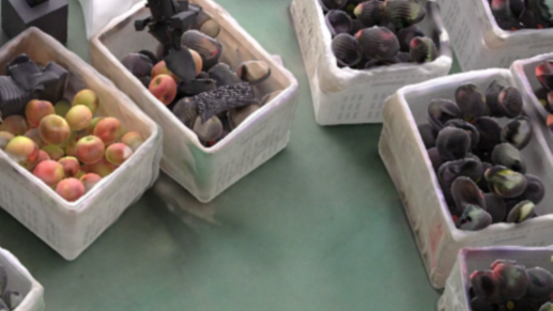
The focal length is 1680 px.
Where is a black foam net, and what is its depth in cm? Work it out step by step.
Position in the image: (188, 70)
Opposite edges: (164, 45), (195, 76)
Apparent size = √((195 − 164)² + (76 − 45)²) = 44 px
Real size ≈ 11.6 cm
Distance = focal length × real size ÷ apparent size = 1680 × 11.6 ÷ 44 = 442.9 cm
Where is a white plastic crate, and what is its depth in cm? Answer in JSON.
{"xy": [52, 212], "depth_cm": 430.2}
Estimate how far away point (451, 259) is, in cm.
438.5
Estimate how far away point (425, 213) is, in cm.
446.7
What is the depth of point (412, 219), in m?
4.619
